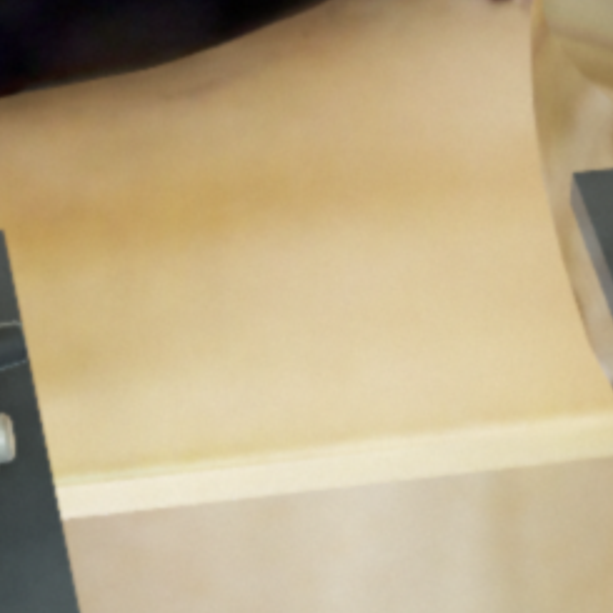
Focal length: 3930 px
[request] Compute the depth of the spot at (496, 98) in camera coordinates. Report lengths in m. A rough figure will do. Answer in a sentence.
[reply] Judging by eye, the spot at (496, 98) is 1.6 m from the camera.
[request] Estimate how far from the lens the spot at (28, 193) is. Report lengths in m. A rough figure will do. Answer in a sentence.
[reply] From the viewpoint of this photo, the spot at (28, 193) is 1.6 m away.
[request] How far does the spot at (273, 146) lie from the point of view of this shot? Report lengths in m. A rough figure will do. Answer in a sentence.
[reply] From the lens, the spot at (273, 146) is about 1.6 m away.
[request] how far apart the spot at (496, 98) and the spot at (153, 341)
Report lengths in m. A rough figure will do. Answer in a sentence.
[reply] A string stretched from the spot at (496, 98) to the spot at (153, 341) would measure 0.2 m.
[request] Let me check the distance from the spot at (273, 146) to the spot at (28, 193). Report lengths in m. A rough figure will do. Answer in a sentence.
[reply] The actual distance between the spot at (273, 146) and the spot at (28, 193) is close to 0.1 m.
